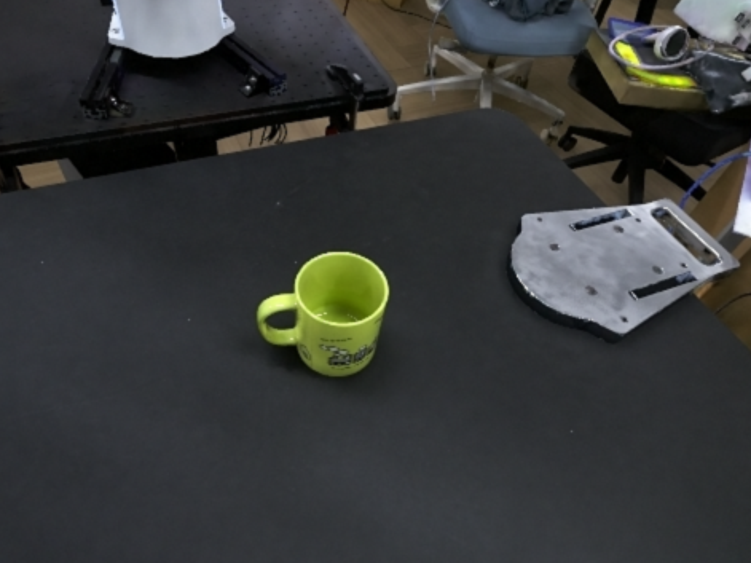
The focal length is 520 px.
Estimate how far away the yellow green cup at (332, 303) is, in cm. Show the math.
Actual size ≈ 12.0 cm
Endpoints: (300, 357), (362, 256)
Size in the image = √((362 - 300)² + (357 - 256)²) = 119 px
Distance from the camera = focal length · actual size / size in the image = 520 · 12.0 / 119 = 52.4 cm
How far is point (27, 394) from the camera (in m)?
0.482
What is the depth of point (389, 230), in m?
0.655
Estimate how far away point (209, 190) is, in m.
0.677
